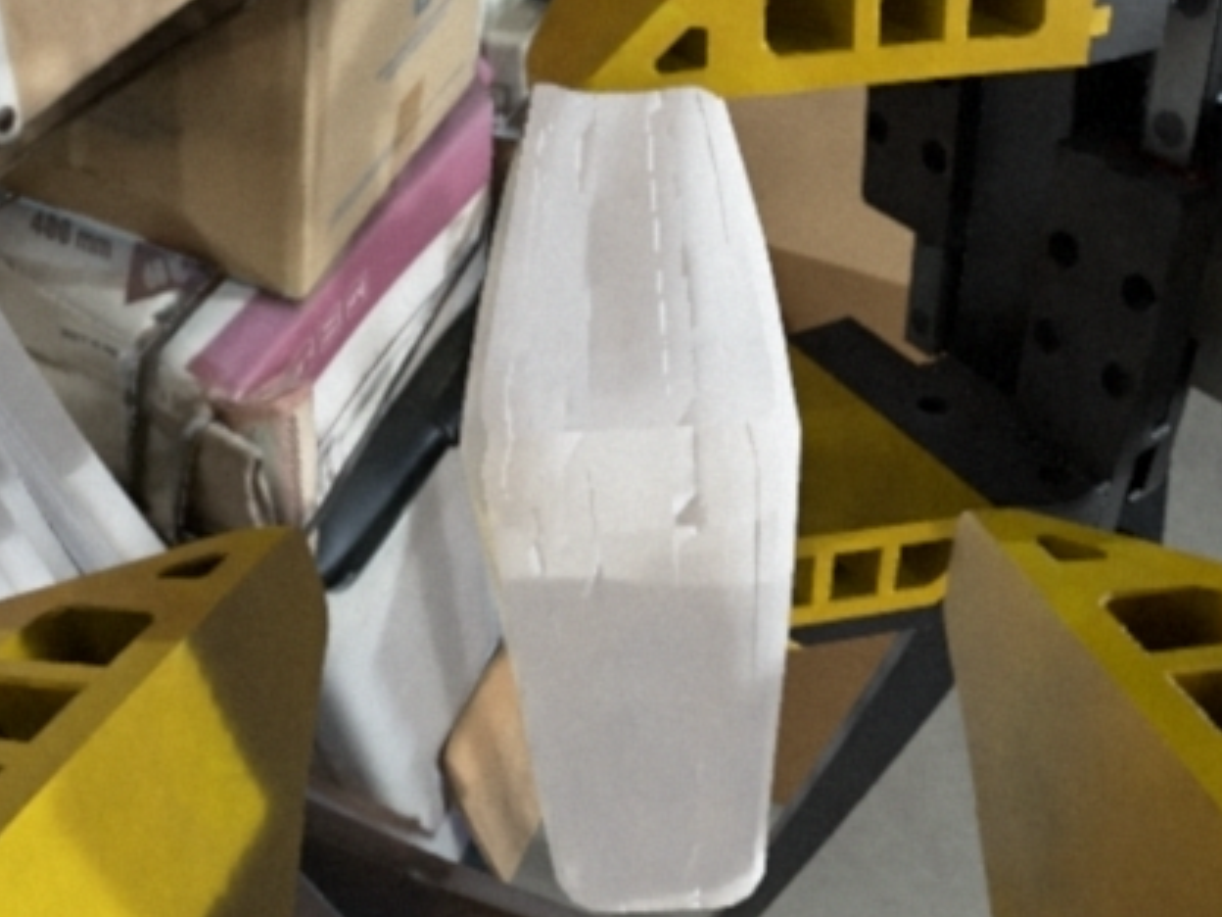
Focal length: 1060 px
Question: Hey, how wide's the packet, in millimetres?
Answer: around 22 mm

